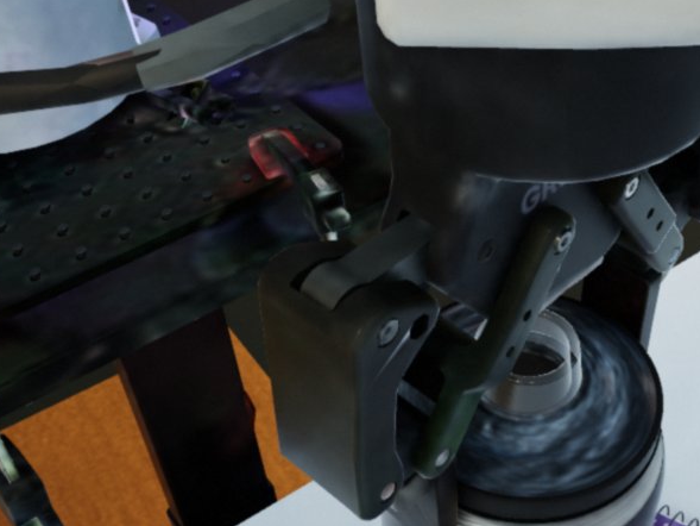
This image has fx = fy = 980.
Is the spot at pixel (161, 414) in excess of 10 inches from the lens?
Yes.
distance from camera to the spot at pixel (414, 166)?
7.5 inches.
Which is nearer to the camera, would you say: the spot at pixel (567, 417) or the spot at pixel (669, 11)?
The spot at pixel (669, 11).
depth of the spot at pixel (687, 87)
6.7 inches.
How much more remote from the camera is the spot at pixel (468, 409) than the spot at pixel (304, 325)?
1.5 inches.
